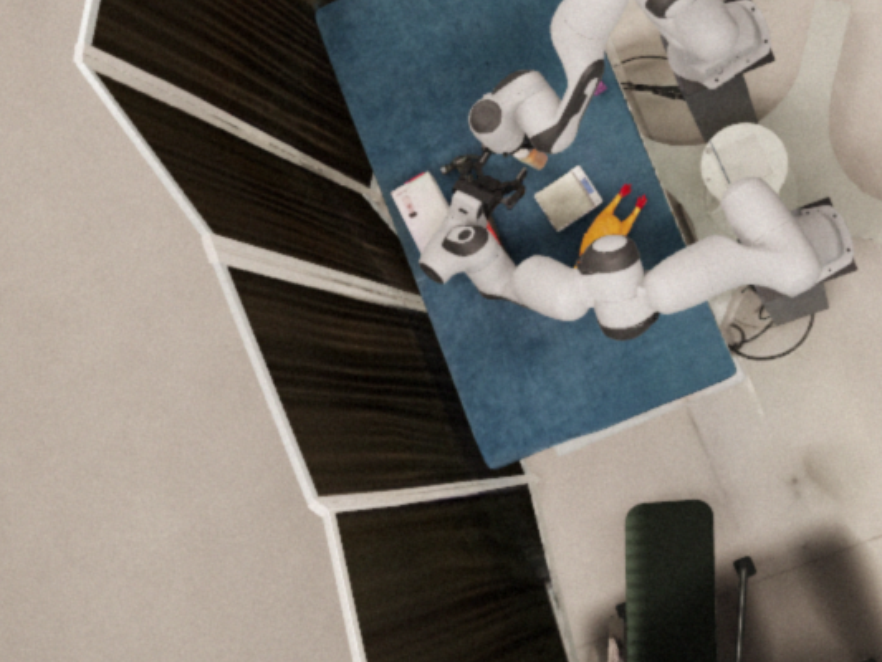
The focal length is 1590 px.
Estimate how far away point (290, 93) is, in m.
3.876
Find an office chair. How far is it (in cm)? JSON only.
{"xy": [666, 604], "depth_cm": 376.4}
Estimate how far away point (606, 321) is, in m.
3.140
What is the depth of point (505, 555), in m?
3.775
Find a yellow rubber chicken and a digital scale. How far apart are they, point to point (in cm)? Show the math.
Yellow rubber chicken: at (611, 224), depth: about 355.2 cm
Digital scale: at (558, 204), depth: about 364.0 cm
Offset across the image: about 11.5 cm
Depth offset = 364.0 - 355.2 = 8.8 cm
Straight-line distance = sqrt(offset across the image^2 + depth offset^2) = sqrt(11.5^2 + 8.8^2) = 14.5 cm
